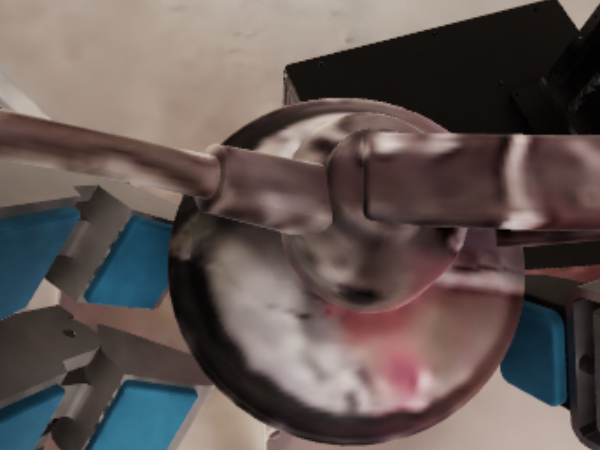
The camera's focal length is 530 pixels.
For my depth test, please say which of the spot at pixel (406,359) and the spot at pixel (53,323) is the farther object.
Answer:
the spot at pixel (53,323)
How far from the camera would you say the spot at pixel (383,272) is?
Answer:
82 mm
How far is the spot at pixel (406,359) located from the spot at pixel (53,323)?
Answer:
78 mm
Between the spot at pixel (383,272) and the spot at pixel (355,396), how far is it?
Answer:
31 mm
What's the range from the camera to the spot at pixel (355,396)?
Answer:
99 mm
